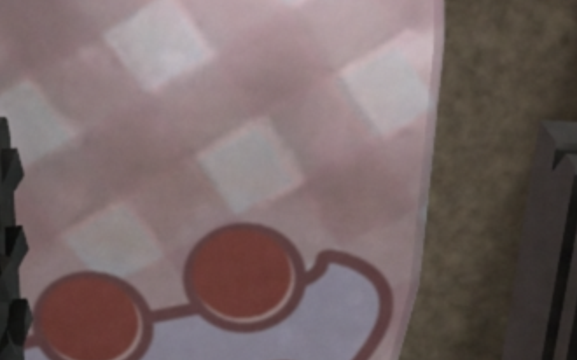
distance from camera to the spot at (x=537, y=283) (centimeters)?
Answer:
6.4 centimeters.
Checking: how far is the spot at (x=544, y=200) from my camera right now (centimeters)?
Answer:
6.3 centimeters.
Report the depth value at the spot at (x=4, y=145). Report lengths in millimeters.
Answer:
The depth is 63 millimeters.
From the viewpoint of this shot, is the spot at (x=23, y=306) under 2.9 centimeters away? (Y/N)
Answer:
N
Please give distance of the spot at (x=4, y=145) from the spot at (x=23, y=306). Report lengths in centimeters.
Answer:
It's about 1.1 centimeters.
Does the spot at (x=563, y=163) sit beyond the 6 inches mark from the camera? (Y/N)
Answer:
N
